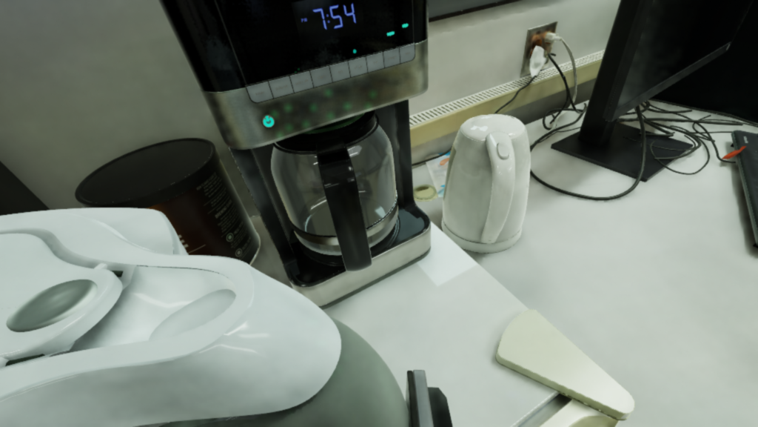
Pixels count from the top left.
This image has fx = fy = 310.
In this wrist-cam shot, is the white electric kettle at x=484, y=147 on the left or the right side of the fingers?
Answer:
right
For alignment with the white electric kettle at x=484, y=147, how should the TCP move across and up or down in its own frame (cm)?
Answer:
16.8 centimetres to the right; 5.0 centimetres up
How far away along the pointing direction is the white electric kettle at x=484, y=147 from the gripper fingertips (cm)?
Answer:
40.4 centimetres
